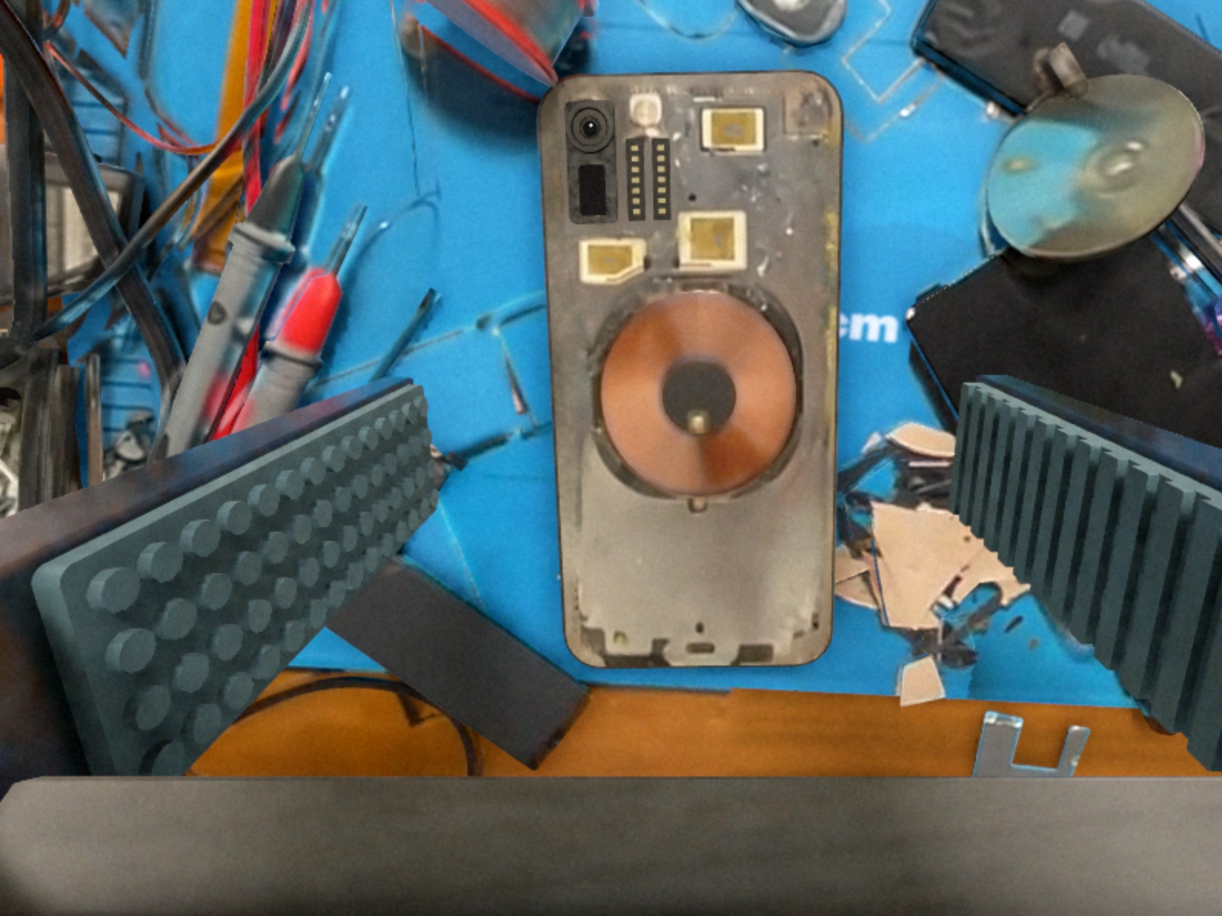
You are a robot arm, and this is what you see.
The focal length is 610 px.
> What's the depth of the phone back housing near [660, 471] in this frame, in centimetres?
Somewhere near 15.8 cm.
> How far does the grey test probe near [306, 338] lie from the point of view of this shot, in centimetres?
It's 15.2 cm away.
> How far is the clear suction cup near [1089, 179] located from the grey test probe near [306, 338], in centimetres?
19.0 cm or so.
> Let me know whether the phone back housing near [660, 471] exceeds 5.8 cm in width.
Yes.
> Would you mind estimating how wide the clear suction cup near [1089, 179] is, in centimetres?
I'd say 4.1 cm.
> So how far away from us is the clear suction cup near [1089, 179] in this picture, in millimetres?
139 mm.
